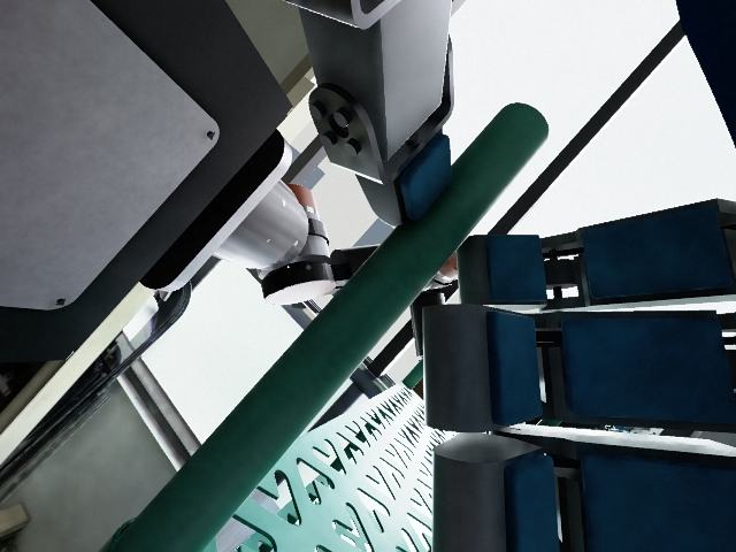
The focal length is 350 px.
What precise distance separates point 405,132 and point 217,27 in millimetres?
184

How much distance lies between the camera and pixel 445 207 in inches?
4.31

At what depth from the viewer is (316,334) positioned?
9.9 centimetres

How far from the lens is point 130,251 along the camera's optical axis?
26.2cm

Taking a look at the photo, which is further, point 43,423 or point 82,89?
point 43,423

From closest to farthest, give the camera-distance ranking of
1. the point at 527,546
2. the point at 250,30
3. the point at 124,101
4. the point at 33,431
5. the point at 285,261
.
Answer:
the point at 527,546 < the point at 124,101 < the point at 285,261 < the point at 250,30 < the point at 33,431

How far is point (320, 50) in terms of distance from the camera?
0.073 m

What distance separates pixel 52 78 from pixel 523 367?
0.750 feet

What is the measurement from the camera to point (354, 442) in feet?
0.817

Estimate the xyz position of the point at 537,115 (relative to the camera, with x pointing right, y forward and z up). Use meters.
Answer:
(0.058, 0.120, 0.055)

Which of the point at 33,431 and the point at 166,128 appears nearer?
the point at 166,128

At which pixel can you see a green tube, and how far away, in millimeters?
[178,507], 86 millimeters

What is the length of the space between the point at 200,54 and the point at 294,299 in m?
0.431

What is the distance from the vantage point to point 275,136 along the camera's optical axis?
31.6 cm

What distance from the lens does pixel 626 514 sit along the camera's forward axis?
0.074m

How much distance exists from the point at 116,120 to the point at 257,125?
9.9 cm

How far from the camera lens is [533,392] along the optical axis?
76 millimetres

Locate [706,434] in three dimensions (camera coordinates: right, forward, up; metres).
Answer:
(0.643, 0.662, -0.300)
